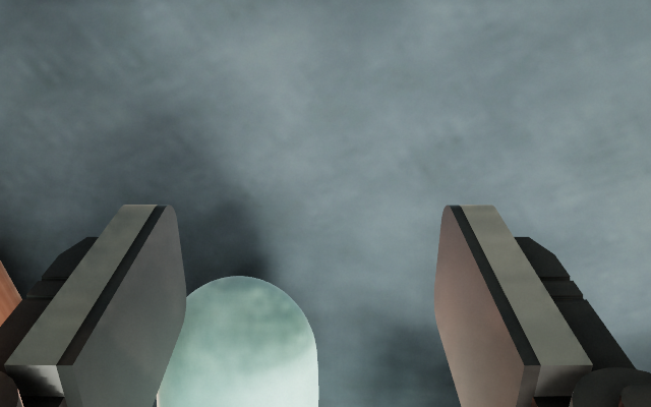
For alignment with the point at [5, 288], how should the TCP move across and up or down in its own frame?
Left 0.059 metres, then down 0.014 metres.
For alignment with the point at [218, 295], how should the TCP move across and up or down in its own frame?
Left 0.017 metres, then down 0.012 metres.
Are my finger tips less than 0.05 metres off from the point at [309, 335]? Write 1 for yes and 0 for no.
1
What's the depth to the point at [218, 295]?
0.102 metres.
